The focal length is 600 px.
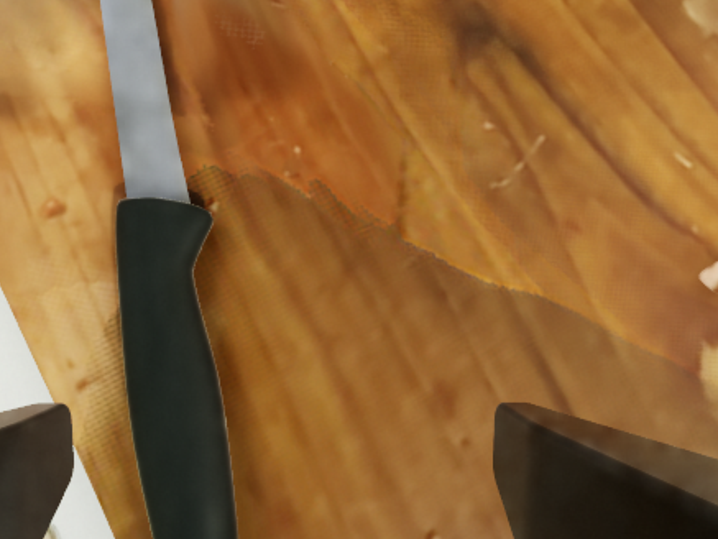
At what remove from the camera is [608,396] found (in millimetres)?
205

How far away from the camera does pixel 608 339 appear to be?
209mm

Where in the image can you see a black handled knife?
(158, 349)

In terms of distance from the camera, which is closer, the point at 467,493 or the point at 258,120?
the point at 467,493

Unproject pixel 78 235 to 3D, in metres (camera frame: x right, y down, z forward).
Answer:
(-0.099, -0.012, 0.206)

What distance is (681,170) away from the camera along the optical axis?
0.224m

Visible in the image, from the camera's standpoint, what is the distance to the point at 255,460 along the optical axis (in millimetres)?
195

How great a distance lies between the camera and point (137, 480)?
0.192 metres

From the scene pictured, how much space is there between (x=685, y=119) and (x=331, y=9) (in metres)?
0.138

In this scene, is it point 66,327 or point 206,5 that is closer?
point 66,327

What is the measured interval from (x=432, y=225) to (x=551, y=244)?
42mm

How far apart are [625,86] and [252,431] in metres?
0.184

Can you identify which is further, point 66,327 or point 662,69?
point 662,69

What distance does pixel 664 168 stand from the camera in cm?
22.4

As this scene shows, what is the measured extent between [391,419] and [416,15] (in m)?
0.150

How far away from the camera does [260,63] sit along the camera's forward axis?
223 mm

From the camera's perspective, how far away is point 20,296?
0.656 ft

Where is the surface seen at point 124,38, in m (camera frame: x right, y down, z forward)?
(-0.086, -0.085, 0.215)
